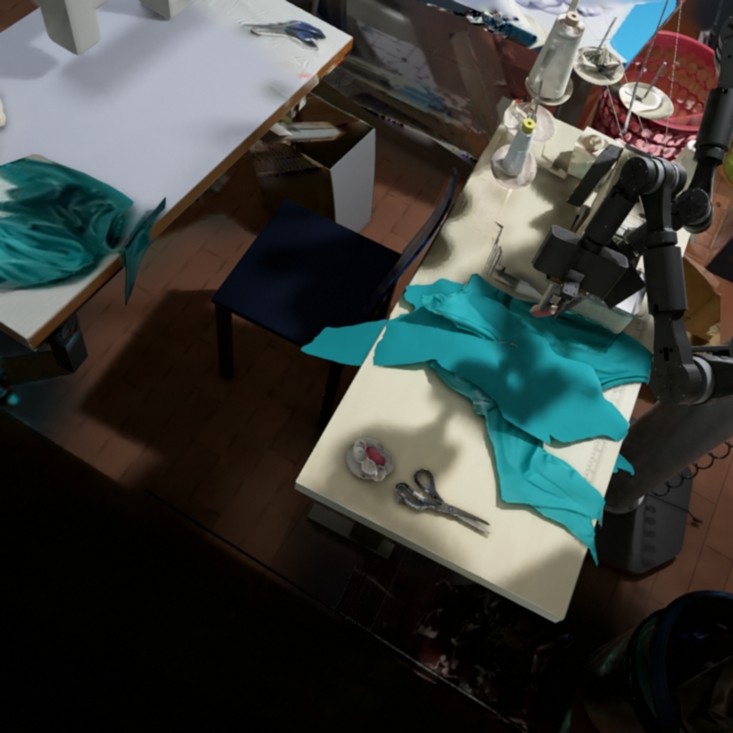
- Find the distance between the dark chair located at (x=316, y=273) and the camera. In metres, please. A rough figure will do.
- About 2.0 m from the camera.
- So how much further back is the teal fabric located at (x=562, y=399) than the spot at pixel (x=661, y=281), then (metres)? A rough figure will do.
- by 0.3 m
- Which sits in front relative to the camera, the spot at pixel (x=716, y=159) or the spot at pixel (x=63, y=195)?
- That would be the spot at pixel (x=716, y=159).
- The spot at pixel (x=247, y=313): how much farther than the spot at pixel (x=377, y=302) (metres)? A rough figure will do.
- 0.3 m farther.
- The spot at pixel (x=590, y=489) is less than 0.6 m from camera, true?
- No
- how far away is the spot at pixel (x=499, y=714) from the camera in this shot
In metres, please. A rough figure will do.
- That's 1.9 m.
